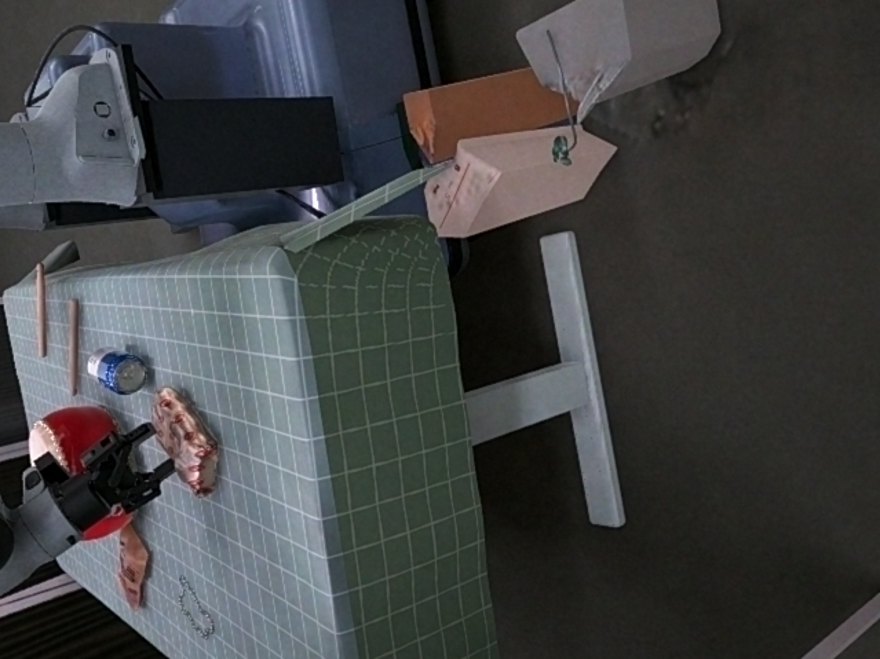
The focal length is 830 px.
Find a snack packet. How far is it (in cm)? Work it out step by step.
Location: (197, 451)
Endpoints: (157, 390), (215, 488)
Apparent size = √((215 − 157)² + (488 − 390)²) = 114 px
Real size ≈ 16.9 cm
Distance = focal length × real size / apparent size = 830 × 16.9 / 114 = 123.0 cm
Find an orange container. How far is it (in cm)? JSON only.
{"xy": [473, 98], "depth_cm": 138.4}
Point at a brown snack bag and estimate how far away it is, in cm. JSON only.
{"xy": [132, 593], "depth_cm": 157.0}
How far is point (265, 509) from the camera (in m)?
1.089
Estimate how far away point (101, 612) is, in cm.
207.8
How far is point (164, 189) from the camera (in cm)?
119.8
